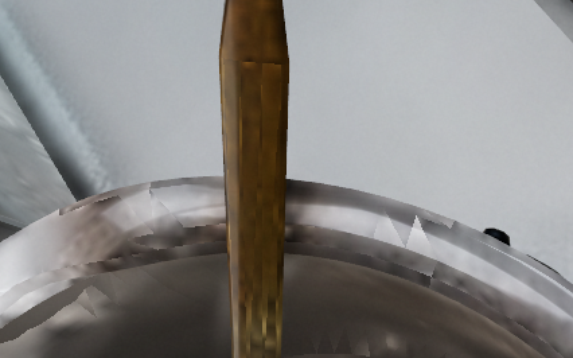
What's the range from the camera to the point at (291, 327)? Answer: Maybe 6.7 in.
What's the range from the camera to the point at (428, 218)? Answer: Maybe 4.6 in.
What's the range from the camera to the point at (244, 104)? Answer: Maybe 4.3 in.
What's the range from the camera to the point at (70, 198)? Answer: Maybe 9.3 in.
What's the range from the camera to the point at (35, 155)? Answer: Maybe 9.2 in.
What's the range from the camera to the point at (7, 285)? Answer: Maybe 5.0 in.
